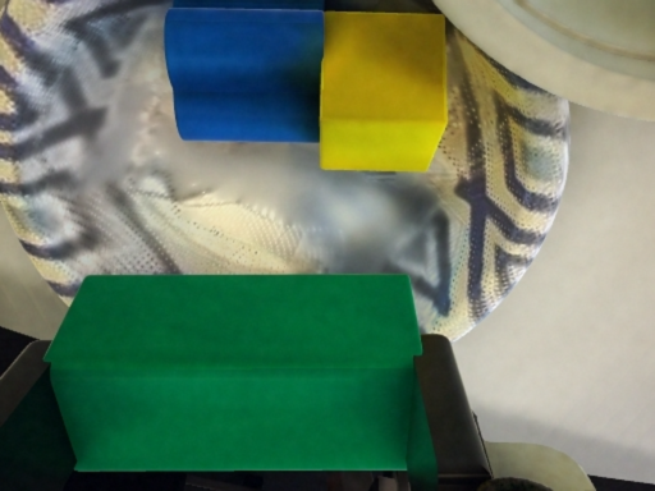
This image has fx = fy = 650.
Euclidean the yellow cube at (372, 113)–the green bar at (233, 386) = 3.0 inches
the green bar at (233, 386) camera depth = 4.0 inches
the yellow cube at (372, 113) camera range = 5.9 inches
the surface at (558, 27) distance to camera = 5.2 inches
